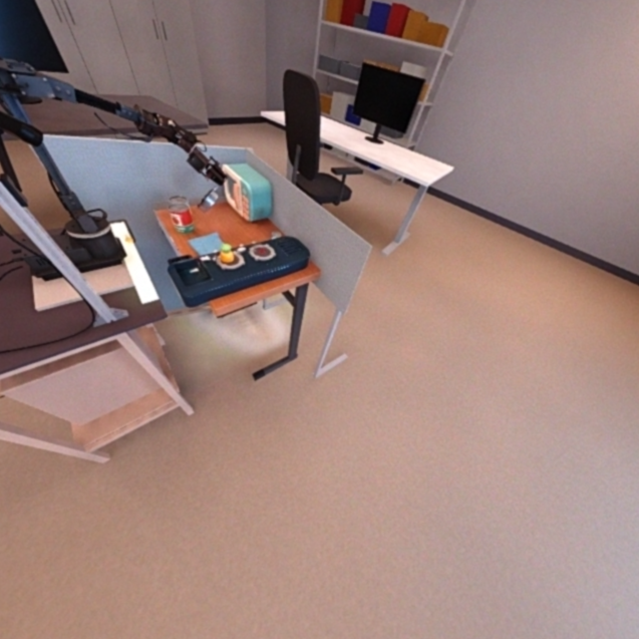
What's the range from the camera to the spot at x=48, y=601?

28.1 inches

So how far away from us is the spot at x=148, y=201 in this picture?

37.1 inches

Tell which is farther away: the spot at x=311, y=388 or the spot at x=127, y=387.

The spot at x=311, y=388

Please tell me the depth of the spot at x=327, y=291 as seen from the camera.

34.3 inches

